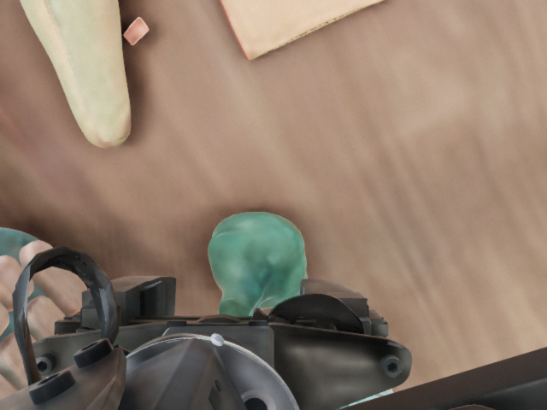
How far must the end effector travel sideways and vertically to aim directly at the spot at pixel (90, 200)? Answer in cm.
7.0 centimeters left and 4.1 centimeters up in the gripper frame.
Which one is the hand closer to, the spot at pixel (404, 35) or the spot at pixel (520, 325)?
The spot at pixel (404, 35) is the nearer one.
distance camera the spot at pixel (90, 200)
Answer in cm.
It's about 23.3 centimeters away.
